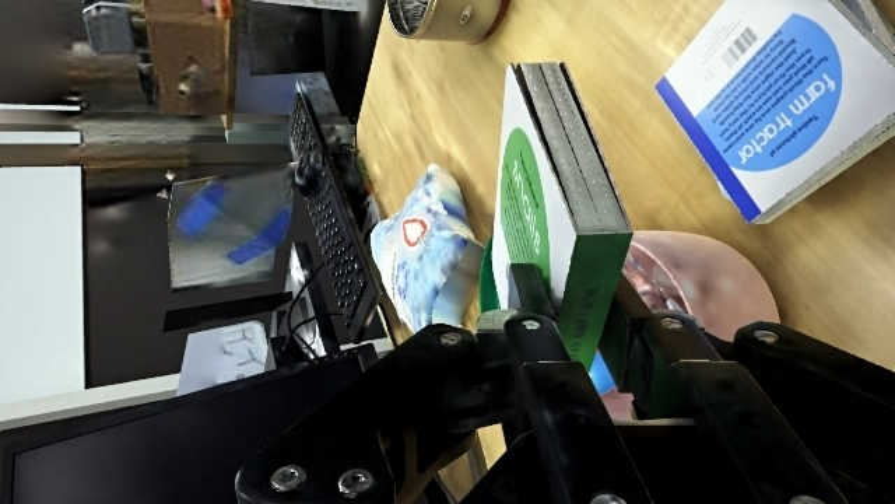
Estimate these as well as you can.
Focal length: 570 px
Relative to where the gripper currently aims, the board book at pixel (806,63) lies 12.9 cm right and 5.9 cm up.
If you compare the point at (856,269) and the point at (525,14), the one nearest the gripper jaws is the point at (856,269).
From the hand's current position, the point at (425,209) is to the left.
The gripper's remaining advance to be level with the board book at pixel (806,63) is 12.0 cm.
